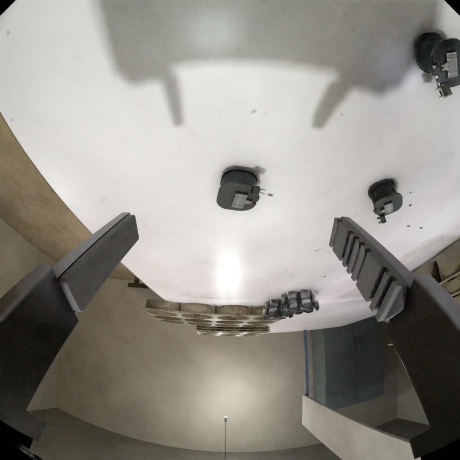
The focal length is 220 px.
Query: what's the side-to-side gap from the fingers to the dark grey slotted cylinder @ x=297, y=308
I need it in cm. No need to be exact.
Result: 14 right
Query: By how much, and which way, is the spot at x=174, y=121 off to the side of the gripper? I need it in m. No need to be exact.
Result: 0.04 left
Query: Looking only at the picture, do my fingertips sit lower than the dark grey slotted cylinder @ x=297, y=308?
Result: no
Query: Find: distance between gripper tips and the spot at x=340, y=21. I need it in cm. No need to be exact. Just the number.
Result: 12
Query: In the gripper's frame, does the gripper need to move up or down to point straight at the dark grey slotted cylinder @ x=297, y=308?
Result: down
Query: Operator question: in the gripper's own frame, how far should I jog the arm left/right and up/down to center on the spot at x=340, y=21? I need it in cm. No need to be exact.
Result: 6 right and 11 up
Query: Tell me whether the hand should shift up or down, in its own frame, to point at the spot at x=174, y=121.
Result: up
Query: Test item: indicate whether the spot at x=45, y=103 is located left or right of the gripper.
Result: left
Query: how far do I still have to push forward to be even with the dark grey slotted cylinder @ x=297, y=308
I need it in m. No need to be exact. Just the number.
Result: 0.27
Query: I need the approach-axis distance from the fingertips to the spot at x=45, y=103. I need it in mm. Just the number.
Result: 50
